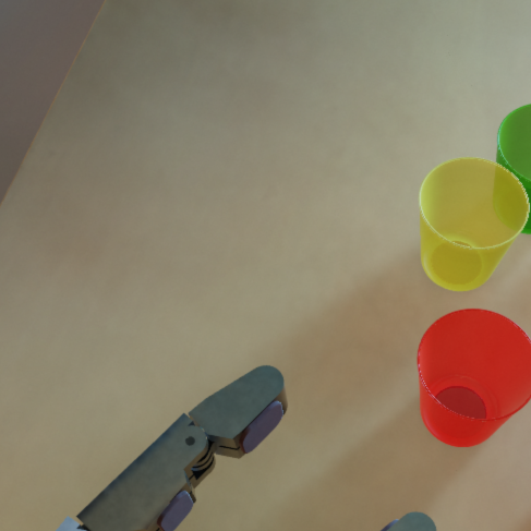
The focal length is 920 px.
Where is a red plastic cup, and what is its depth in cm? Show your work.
Pixel: (460, 350)
Edge pixels: (478, 308), (478, 444)
Apparent size = 444 - 308 = 136 px
Real size ≈ 9.4 cm
Depth = focal length · real size / apparent size = 920 · 9.4 / 136 = 63.6 cm
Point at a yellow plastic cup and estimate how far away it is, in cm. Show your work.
Pixel: (460, 207)
Edge pixels: (474, 157), (474, 288)
Apparent size = 288 - 157 = 131 px
Real size ≈ 9.8 cm
Depth = focal length · real size / apparent size = 920 · 9.8 / 131 = 68.8 cm
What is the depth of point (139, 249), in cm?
70.8
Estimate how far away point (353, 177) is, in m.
0.754
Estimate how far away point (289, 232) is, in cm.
72.4
